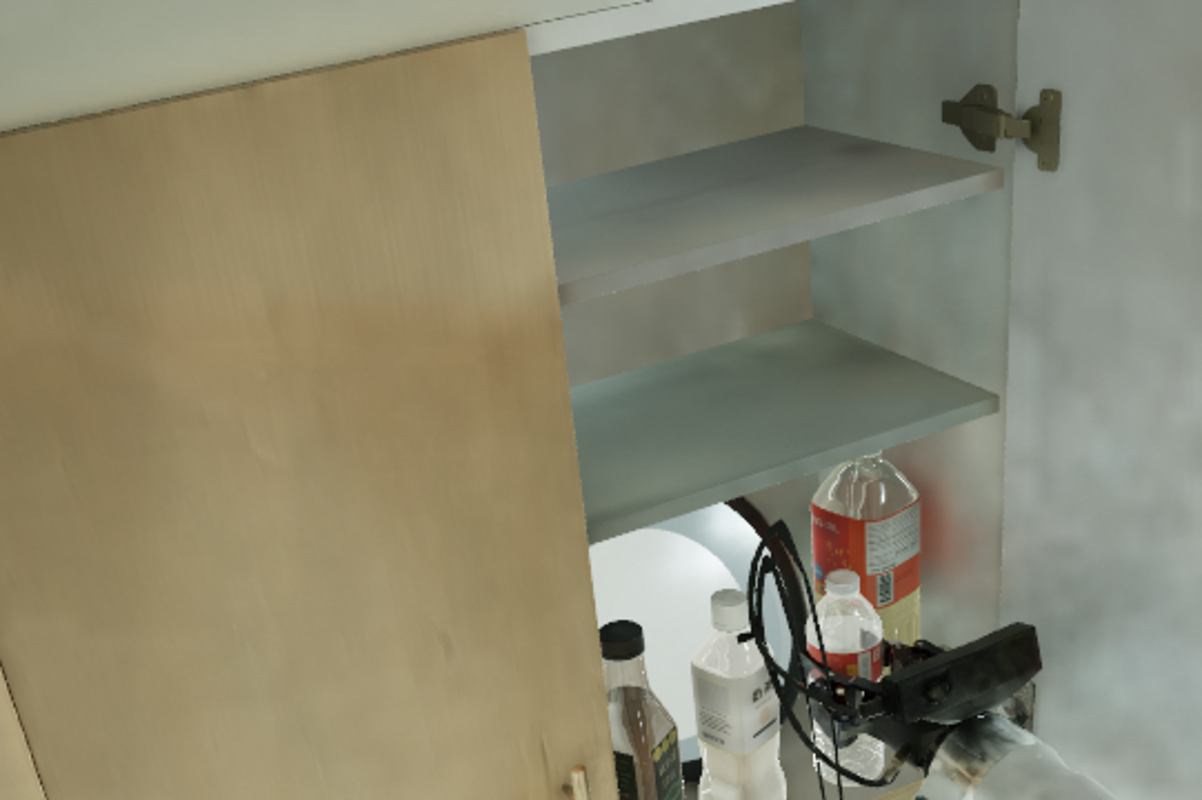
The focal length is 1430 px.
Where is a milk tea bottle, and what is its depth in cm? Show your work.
Position in the image: (752, 794)
Opposite edges: (695, 728), (779, 722)
Span in pixels = sqrt((779 - 695)**2 + (728 - 722)**2) = 84 px
Physical span ~ 7.2 cm
Distance from the camera = focal length * physical span / span in pixels = 1430 * 7.2 / 84 = 122.6 cm
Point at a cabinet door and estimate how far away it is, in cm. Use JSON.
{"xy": [298, 652], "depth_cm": 96.6}
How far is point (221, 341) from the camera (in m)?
0.866
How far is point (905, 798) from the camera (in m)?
1.286
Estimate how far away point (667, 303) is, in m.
1.320
